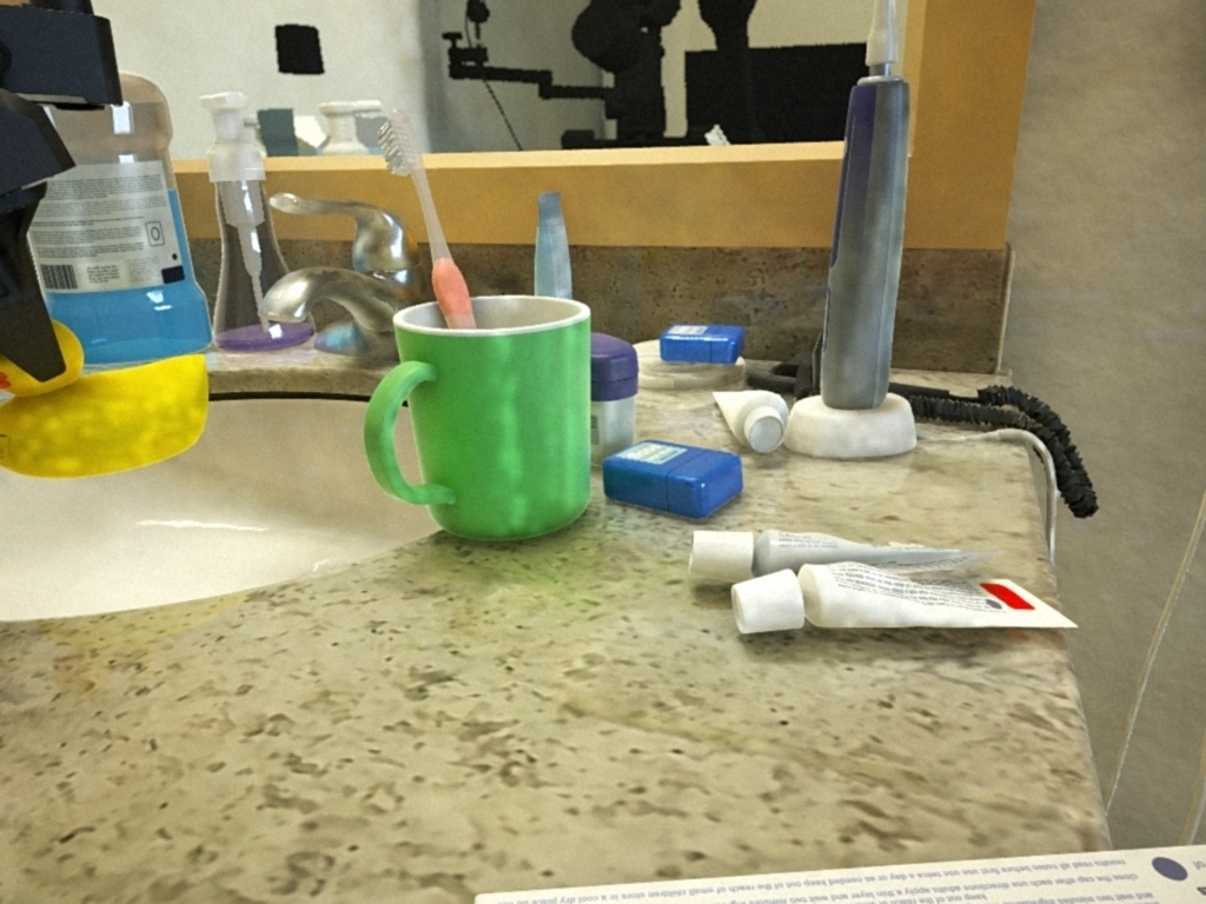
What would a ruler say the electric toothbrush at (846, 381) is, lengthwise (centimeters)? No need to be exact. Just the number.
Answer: 16
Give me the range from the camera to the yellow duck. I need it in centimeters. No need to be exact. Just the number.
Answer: 34
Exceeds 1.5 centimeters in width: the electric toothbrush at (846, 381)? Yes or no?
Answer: Yes
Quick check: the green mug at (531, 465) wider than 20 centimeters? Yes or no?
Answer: No
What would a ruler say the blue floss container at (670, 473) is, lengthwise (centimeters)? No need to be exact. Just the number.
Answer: 6
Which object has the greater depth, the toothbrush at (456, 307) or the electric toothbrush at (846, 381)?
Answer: electric toothbrush
